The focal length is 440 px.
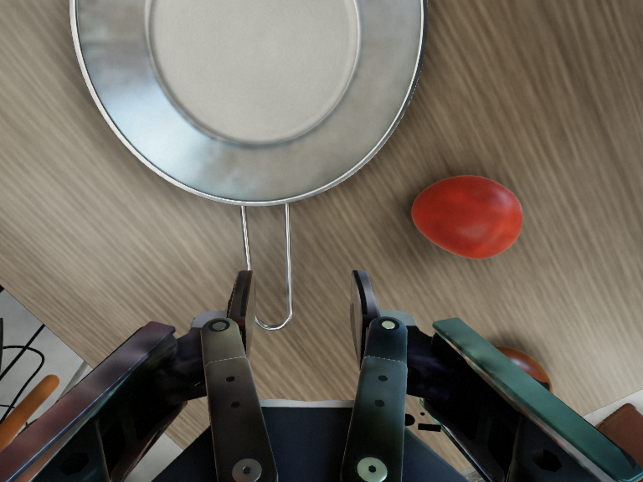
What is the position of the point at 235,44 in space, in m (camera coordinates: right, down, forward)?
(-0.037, -0.085, 0.189)

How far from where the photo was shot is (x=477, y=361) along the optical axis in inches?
4.84

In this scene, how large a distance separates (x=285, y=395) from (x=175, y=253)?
11.4cm

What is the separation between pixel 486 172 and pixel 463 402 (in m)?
0.125

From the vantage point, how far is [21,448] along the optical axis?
9.1 cm

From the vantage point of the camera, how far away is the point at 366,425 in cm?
9.8

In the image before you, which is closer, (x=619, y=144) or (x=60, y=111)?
(x=60, y=111)

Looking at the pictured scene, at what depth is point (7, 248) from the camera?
0.220 meters

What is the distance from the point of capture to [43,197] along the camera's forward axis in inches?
8.28

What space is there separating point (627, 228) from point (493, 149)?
90 millimetres

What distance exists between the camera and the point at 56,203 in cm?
21.2

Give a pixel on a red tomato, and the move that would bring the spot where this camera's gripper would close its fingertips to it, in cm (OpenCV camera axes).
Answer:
(491,209), offset (8.0, -3.4, 0.5)

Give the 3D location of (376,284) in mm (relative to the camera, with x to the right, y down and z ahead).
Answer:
(30, 24, 245)

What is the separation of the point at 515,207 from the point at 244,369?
140mm

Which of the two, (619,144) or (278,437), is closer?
(278,437)

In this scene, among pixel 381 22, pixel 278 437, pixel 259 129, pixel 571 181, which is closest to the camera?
pixel 278 437

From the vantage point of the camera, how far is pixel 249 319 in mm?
161

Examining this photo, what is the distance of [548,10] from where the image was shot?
0.643 ft
